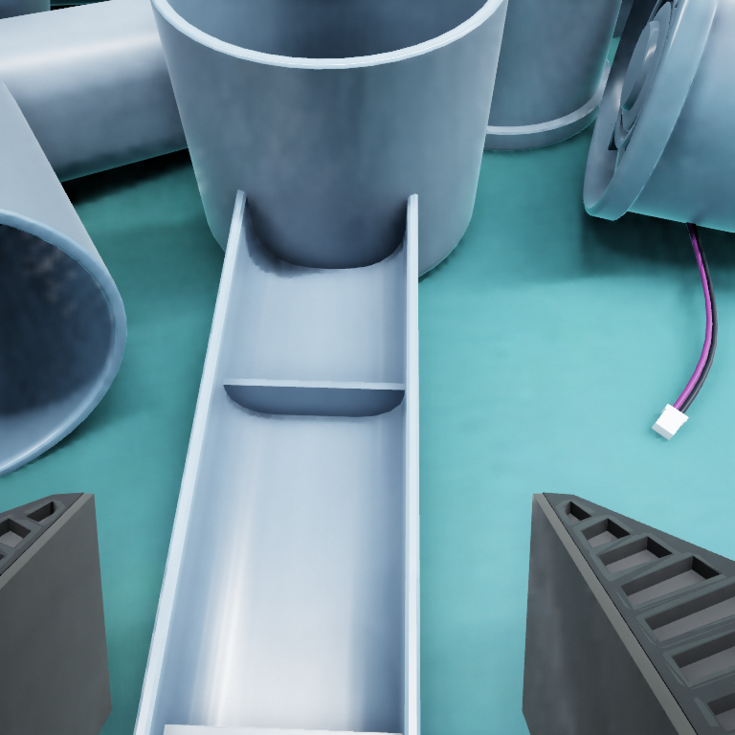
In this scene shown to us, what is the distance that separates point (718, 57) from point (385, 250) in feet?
0.211

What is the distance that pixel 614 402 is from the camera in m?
0.134

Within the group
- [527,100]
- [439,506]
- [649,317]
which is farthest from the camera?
[527,100]

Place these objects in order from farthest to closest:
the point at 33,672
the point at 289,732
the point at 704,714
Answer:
the point at 289,732 > the point at 33,672 > the point at 704,714

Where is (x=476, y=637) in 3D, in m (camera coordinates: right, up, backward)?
(0.017, -0.041, -0.109)

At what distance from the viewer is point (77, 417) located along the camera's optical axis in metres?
0.124

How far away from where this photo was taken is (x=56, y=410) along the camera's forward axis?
127 mm

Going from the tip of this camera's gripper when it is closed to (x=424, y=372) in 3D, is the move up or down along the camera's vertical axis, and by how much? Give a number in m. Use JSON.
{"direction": "up", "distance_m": 0.025}

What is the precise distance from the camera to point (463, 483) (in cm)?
12.4

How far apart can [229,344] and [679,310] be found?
92mm

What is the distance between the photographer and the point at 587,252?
15.7cm

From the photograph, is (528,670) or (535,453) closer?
(528,670)

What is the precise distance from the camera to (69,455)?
0.419 feet

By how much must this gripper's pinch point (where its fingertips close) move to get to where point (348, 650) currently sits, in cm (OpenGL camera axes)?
(0.3, -1.3, -1.7)

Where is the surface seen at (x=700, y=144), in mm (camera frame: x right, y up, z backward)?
(58, 39, -126)

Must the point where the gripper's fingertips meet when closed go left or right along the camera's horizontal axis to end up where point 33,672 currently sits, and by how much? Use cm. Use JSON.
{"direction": "left", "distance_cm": 2.4}

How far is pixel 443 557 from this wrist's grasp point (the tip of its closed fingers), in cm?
3.8

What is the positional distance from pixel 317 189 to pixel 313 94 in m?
0.019

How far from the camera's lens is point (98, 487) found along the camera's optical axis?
0.407 ft

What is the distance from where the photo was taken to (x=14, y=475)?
12.5cm

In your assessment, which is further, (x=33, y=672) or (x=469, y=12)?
(x=469, y=12)

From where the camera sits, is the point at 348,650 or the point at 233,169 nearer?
the point at 348,650

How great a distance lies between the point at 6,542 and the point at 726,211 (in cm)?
13.2

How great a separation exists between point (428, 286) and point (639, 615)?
0.338 feet

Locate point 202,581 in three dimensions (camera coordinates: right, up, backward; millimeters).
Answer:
(-23, -30, -102)

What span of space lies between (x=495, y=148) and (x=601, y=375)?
0.068 meters

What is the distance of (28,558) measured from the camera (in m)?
0.064
